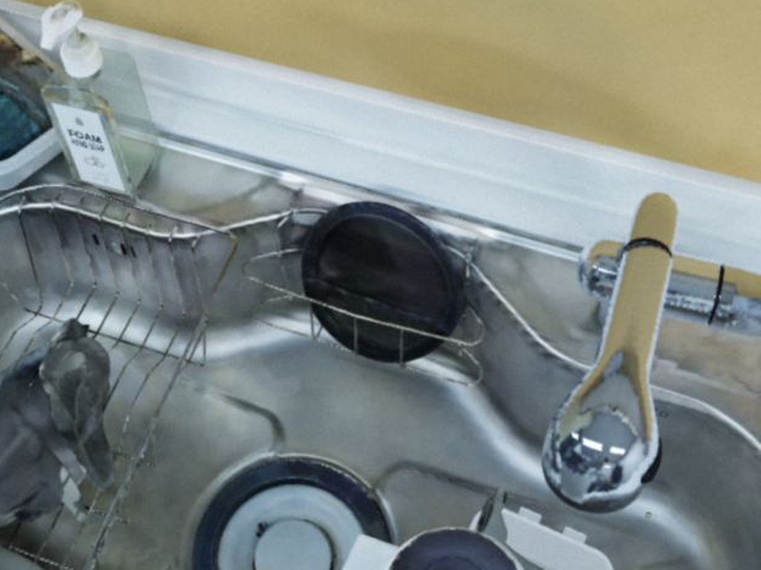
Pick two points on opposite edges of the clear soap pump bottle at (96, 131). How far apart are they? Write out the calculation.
Real size ≈ 8.7 cm
Edge pixels: (60, 144), (150, 113)
Size in pixels = √((150 − 60)² + (144 − 113)²) = 95 px
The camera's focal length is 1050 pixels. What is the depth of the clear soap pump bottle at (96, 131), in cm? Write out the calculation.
Distance from the camera = focal length × real size / size in pixels = 1050 × 8.7 / 95 = 96.2 cm
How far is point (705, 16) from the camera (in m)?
0.757
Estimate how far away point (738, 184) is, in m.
0.864
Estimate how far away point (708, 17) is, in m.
0.757
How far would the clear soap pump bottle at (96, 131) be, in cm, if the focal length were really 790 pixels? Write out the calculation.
Distance from the camera = focal length × real size / size in pixels = 790 × 8.7 / 95 = 72.3 cm
